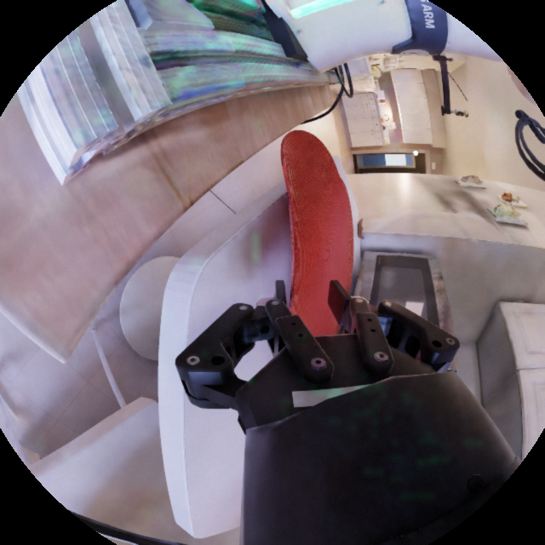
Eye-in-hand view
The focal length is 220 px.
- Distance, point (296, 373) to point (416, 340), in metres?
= 0.084
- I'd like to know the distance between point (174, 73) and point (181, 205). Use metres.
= 0.069
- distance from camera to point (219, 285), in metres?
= 0.143
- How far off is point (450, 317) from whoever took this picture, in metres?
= 0.399
